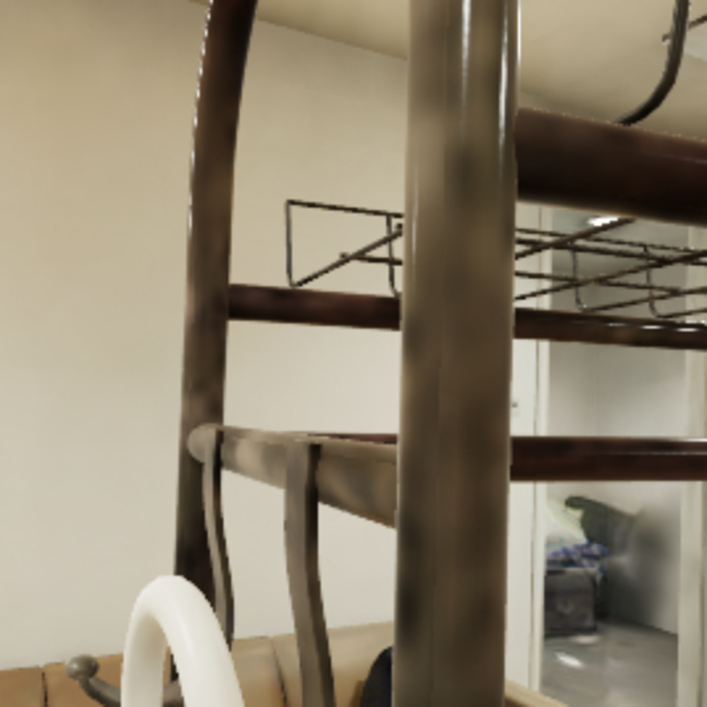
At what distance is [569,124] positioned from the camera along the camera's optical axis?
5.51 inches

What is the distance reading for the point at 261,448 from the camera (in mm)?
219

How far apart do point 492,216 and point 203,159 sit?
219mm

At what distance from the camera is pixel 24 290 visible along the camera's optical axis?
185.2 cm

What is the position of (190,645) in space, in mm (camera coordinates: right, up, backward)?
(-19, -34, -85)

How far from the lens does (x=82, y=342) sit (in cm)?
191.4

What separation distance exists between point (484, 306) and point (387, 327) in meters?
0.235

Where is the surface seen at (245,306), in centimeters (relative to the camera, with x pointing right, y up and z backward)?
(-4.8, 1.9, -33.3)

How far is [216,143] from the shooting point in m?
0.323

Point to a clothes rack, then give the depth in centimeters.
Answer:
[448, 74], 13.1 centimeters

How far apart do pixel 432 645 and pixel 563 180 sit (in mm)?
83

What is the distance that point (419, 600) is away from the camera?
124 millimetres

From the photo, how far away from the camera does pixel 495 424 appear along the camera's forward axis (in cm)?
12.7

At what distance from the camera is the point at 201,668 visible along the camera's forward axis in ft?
0.270
